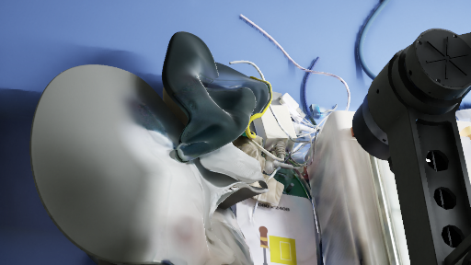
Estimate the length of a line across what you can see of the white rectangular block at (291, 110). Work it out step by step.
Real size ~ 3.4 cm
Edge pixels: (281, 98), (300, 121)
Size in pixels = sqrt((300 - 281)**2 + (121 - 98)**2) = 30 px
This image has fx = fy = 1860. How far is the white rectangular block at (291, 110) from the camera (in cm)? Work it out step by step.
Depth = focal length * real size / size in pixels = 1860 * 3.4 / 30 = 210.8 cm
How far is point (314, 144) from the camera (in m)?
2.012
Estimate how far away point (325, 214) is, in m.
1.991
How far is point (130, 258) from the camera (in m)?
1.776
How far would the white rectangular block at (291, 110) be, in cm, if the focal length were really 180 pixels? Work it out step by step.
Depth = focal length * real size / size in pixels = 180 * 3.4 / 30 = 20.4 cm
